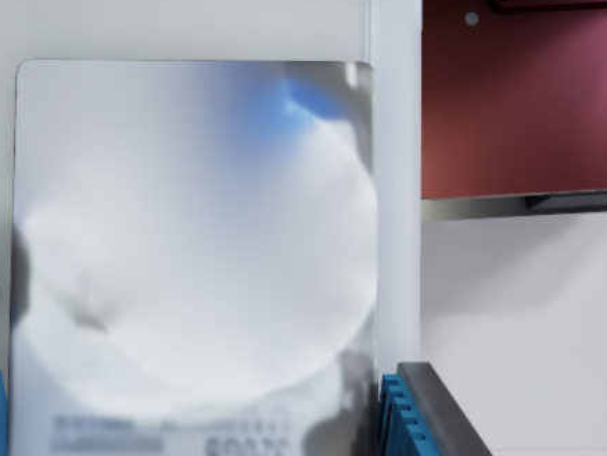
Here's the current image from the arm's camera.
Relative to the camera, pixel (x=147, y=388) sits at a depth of 0.11 meters.
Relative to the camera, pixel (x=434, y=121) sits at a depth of 0.61 meters.
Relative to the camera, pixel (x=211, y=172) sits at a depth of 0.12 meters.
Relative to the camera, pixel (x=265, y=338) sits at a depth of 0.11 meters.
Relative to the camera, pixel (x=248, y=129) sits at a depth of 0.12 meters.
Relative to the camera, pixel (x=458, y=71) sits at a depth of 0.62 meters.
